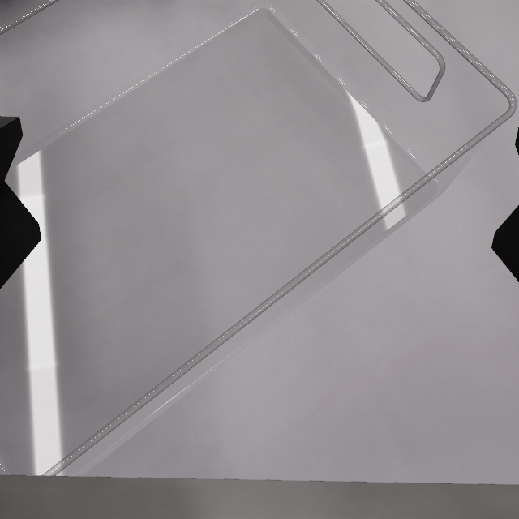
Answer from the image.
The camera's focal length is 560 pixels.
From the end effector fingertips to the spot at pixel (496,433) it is 208mm.
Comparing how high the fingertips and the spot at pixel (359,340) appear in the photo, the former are higher.
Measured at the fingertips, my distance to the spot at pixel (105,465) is 194mm.
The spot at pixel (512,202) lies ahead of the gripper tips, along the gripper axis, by 170mm.
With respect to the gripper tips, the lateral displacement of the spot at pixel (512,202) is 128mm right.
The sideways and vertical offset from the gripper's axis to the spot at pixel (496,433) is 106mm right and 156mm down.
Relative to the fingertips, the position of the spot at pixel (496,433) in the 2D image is lower.
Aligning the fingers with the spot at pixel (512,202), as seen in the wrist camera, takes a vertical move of 75mm down.
